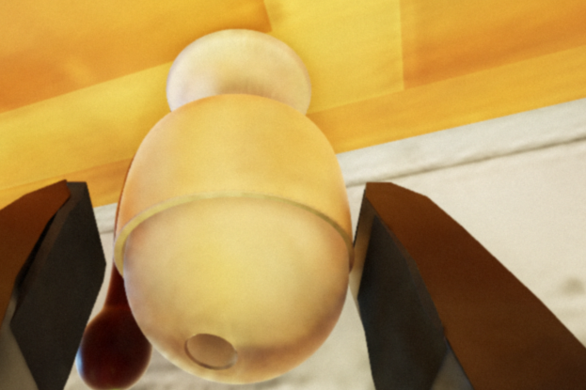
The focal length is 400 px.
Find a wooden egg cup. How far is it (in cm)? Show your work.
Location: (227, 112)
Edges: (135, 154), (333, 151)
Apparent span = √((333 - 135)² + (154 - 151)²) = 198 px
True span ≈ 3.9 cm
Depth = focal length · true span / apparent span = 400 · 3.9 / 198 = 7.9 cm
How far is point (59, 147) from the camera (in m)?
0.13
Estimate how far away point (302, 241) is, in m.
0.06
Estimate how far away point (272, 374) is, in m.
0.07
